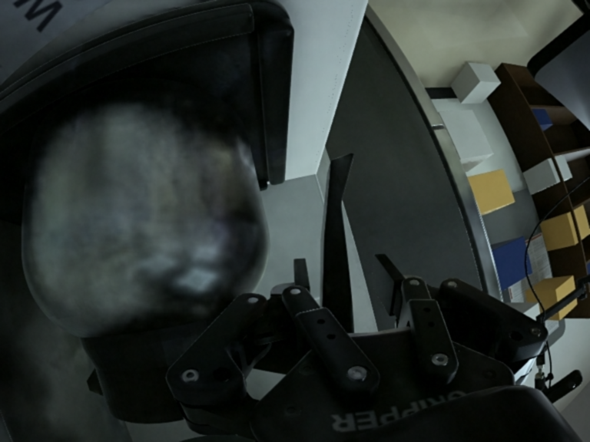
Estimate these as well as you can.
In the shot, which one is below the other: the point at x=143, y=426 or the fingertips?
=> the point at x=143, y=426
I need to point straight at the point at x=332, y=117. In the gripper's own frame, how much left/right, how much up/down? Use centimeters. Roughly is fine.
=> 1 cm right, 10 cm up
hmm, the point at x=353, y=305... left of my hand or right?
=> right
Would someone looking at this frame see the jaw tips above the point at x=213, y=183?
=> no
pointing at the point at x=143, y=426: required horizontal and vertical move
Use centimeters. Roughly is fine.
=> 24 cm left, 28 cm down
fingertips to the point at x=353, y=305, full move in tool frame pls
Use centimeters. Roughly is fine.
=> 5 cm right, 12 cm down, 14 cm forward
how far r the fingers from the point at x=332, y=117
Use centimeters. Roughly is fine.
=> 14 cm
